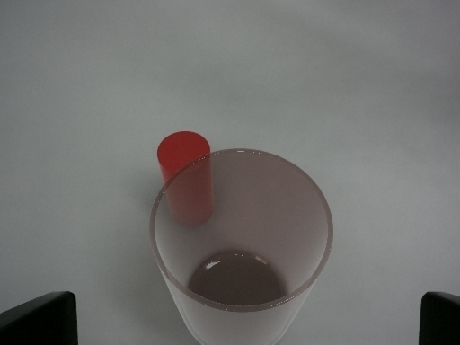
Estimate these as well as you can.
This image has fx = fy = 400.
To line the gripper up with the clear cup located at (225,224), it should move 0.7 cm to the left and 0.4 cm up.
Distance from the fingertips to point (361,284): 13.2 cm.
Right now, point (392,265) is 14.8 cm from the gripper tips.
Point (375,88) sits 25.7 cm from the gripper's fingertips.
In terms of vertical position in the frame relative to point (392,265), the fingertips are further down.
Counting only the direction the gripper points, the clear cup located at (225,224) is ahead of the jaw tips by 9.5 cm.
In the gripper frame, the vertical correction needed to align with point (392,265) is 2.6 cm down.
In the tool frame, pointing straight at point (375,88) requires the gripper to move up.
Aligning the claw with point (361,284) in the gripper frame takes 6.9 cm to the right and 3.4 cm down.
